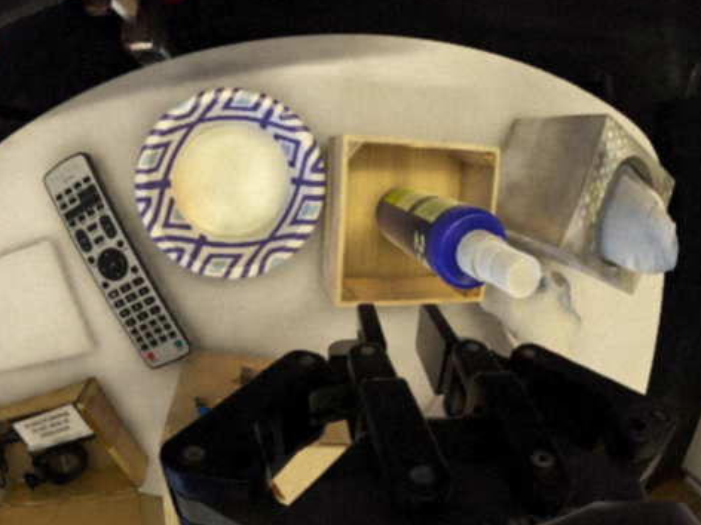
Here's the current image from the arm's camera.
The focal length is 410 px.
Input: In three-dimensional space, how far apart are the silver black remote at (88, 229) and the patterned paper plate at (219, 163)?
1) 127 millimetres
2) 72 millimetres
Output: 1
Input: Of the patterned paper plate at (219, 163) and the blue spray bottle at (429, 218), which one is farther from the camera?
1) the blue spray bottle
2) the patterned paper plate
Output: 2
Input: Please compute the straight-line distance between the surface at (291, 451) and the surface at (566, 11).
1) 2656 millimetres
2) 1560 millimetres
Output: 2
Input: need distance the surface at (126, 392) to the blue spray bottle at (429, 218)
1) 340 millimetres
2) 191 millimetres
3) 607 millimetres
4) 1084 millimetres
Output: 1
Input: Which is the more distant of the surface at (566, 11) and the silver black remote at (88, 229)?
1) the silver black remote at (88, 229)
2) the surface at (566, 11)
Output: 2
Input: Can you see whether the surface at (126, 392) or the surface at (125, 135) is farther from the camera?
1) the surface at (126, 392)
2) the surface at (125, 135)
Output: 1
